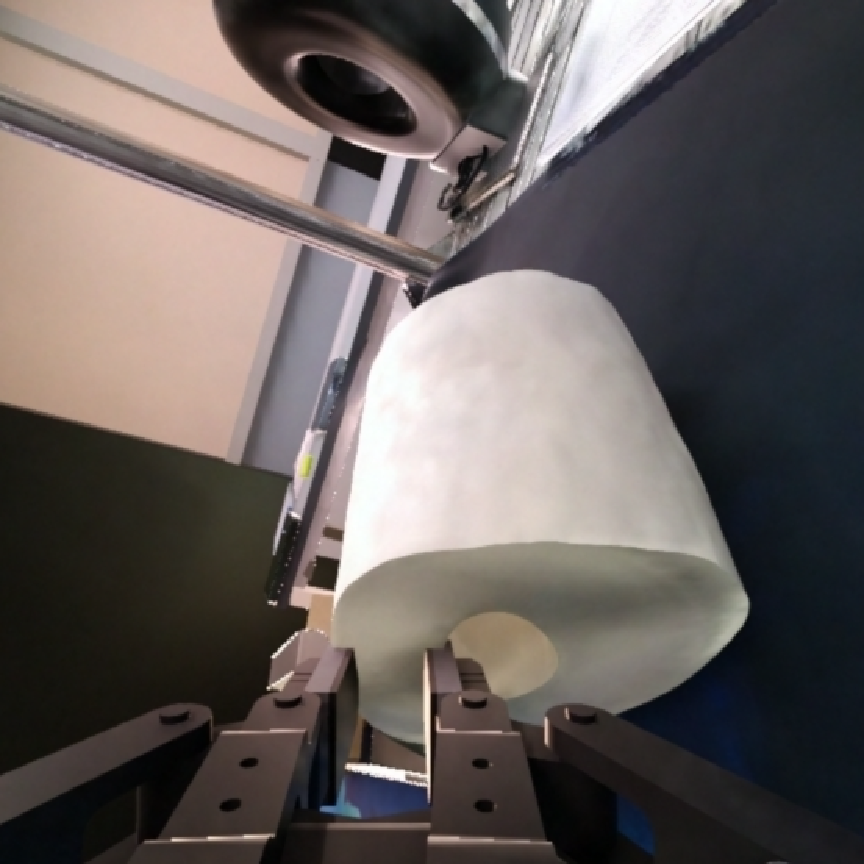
Input: As viewed from the wrist camera, by how much is the white paper sheets at [628, 42] above or below the gripper's line?
a) down: 27.3 centimeters b) up: 27.3 centimeters
Output: b)
Input: How big is the sideways gap from the hand to the white paper sheets at [628, 42], and which way?
a) right: 11.6 centimeters b) left: 11.6 centimeters
Output: a)
Input: Given the gripper's current pointing direction, how far ahead of the fingertips is the white paper sheets at [628, 42]?
a) 21.7 centimeters b) 9.1 centimeters c) 14.1 centimeters
Output: c)
